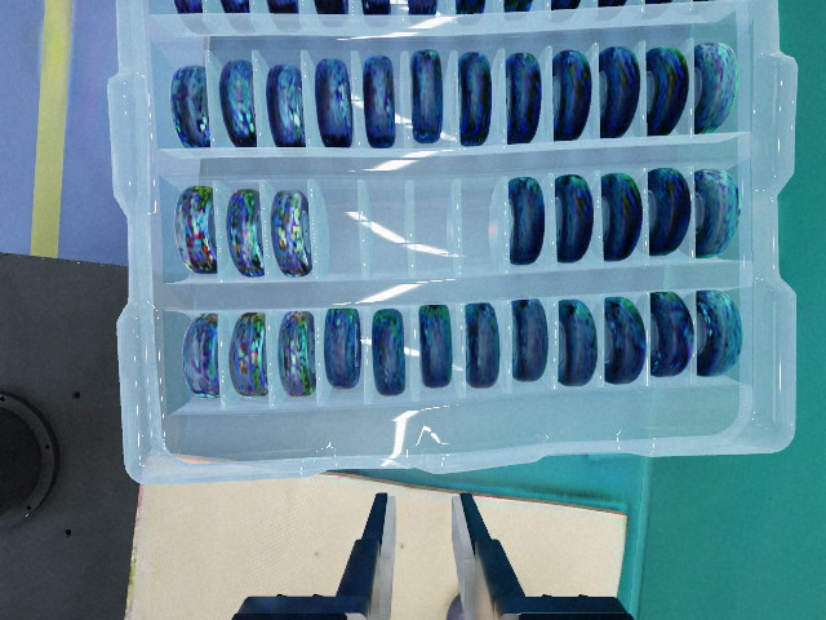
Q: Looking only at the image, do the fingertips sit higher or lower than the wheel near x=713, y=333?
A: Lower
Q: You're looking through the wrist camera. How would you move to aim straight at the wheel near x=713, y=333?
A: Right: 0.138 meters, then up: 0.066 meters
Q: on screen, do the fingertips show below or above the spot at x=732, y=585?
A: Above
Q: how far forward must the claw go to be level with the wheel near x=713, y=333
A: 0.052 meters
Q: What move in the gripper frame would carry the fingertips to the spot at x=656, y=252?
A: Right: 0.116 meters, then up: 0.105 meters, then forward: 0.064 meters
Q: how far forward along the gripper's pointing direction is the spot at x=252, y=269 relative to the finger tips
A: 0.058 meters
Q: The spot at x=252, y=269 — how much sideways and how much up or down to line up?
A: Left: 0.082 meters, then up: 0.096 meters
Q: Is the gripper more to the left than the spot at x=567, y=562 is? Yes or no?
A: Yes
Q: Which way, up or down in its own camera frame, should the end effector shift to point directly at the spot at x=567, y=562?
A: Down
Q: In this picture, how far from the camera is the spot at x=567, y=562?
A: 0.285 meters
